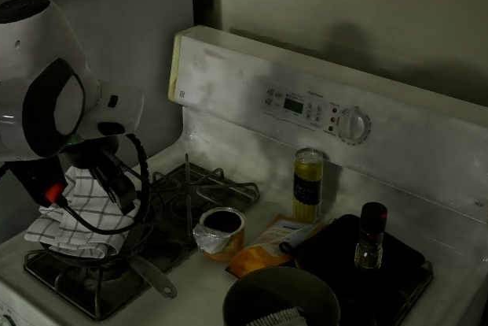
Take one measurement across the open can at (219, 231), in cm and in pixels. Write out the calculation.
Actual span ≈ 10.5 cm
Edges: (219, 207), (219, 263)
Span in the image = 263 − 207 = 56 px
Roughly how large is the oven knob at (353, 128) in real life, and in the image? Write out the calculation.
Actual span ≈ 5.3 cm
Edges: (346, 112), (358, 138)
Span in the image = √((358 − 346)² + (138 − 112)²) = 29 px
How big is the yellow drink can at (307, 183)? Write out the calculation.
Actual span ≈ 14.5 cm
Edges: (306, 220), (308, 148)
Span in the image = √((308 − 306)² + (220 − 148)²) = 72 px
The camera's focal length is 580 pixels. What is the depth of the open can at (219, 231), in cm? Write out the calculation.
Distance from the camera = focal length × actual span ÷ span in the image = 580 × 10.5 ÷ 56 = 108.8 cm
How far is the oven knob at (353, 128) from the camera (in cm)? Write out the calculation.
Distance from the camera = focal length × actual span ÷ span in the image = 580 × 5.3 ÷ 29 = 106.0 cm
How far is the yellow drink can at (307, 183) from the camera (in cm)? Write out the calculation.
Distance from the camera = focal length × actual span ÷ span in the image = 580 × 14.5 ÷ 72 = 116.8 cm
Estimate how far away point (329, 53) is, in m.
1.321
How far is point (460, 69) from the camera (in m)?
1.154
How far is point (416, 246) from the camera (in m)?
1.105
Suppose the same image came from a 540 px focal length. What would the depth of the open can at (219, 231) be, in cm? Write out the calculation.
Distance from the camera = focal length × actual span ÷ span in the image = 540 × 10.5 ÷ 56 = 101.2 cm
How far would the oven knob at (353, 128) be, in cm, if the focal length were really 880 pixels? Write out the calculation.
Distance from the camera = focal length × actual span ÷ span in the image = 880 × 5.3 ÷ 29 = 160.8 cm
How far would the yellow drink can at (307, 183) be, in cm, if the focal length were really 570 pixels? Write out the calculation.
Distance from the camera = focal length × actual span ÷ span in the image = 570 × 14.5 ÷ 72 = 114.8 cm
